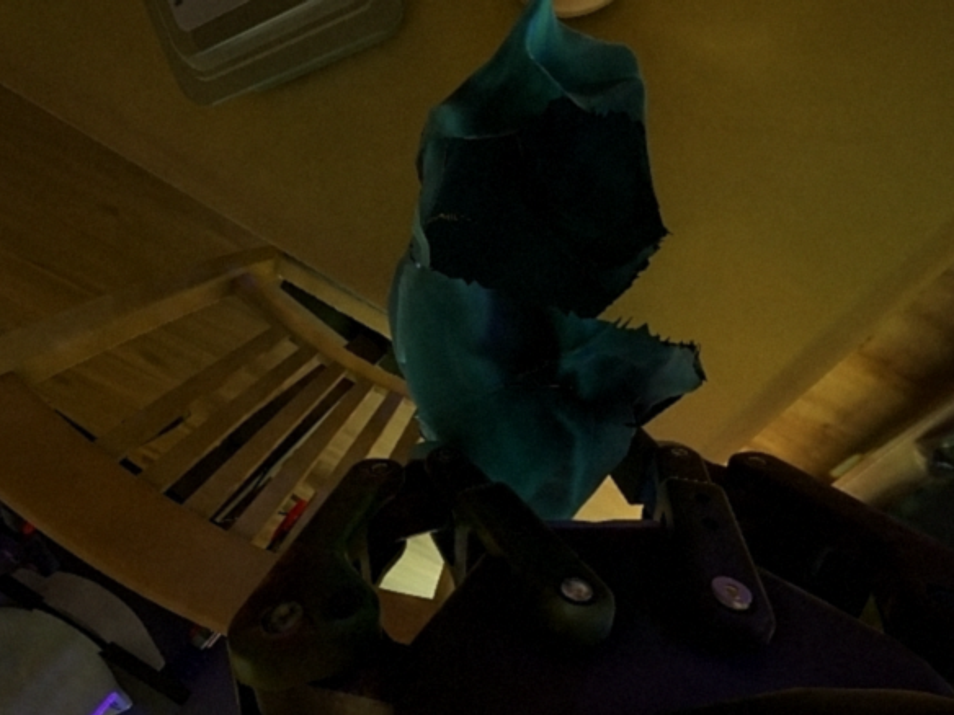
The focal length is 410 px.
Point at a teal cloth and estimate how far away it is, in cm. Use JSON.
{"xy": [538, 275], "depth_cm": 21.9}
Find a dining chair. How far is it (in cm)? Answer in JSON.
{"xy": [188, 570], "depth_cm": 31.8}
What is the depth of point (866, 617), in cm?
8.2
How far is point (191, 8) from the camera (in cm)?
19.3
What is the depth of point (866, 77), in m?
0.199
